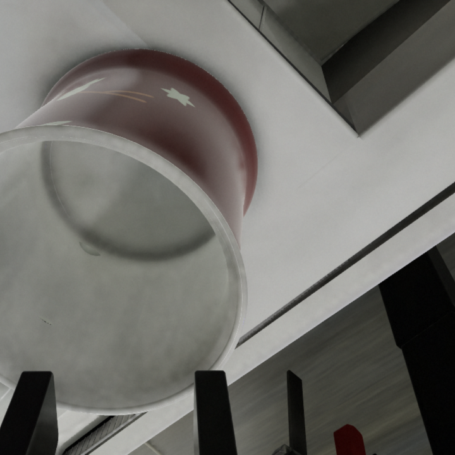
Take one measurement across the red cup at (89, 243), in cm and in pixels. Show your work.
True size ≈ 12.3 cm
Opposite edges: (77, 65), (101, 415)
Size in pixels = √((101 − 77)² + (415 − 65)²) = 351 px
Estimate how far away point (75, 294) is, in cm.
21.9
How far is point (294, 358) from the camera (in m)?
1.493
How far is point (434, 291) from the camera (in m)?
0.652
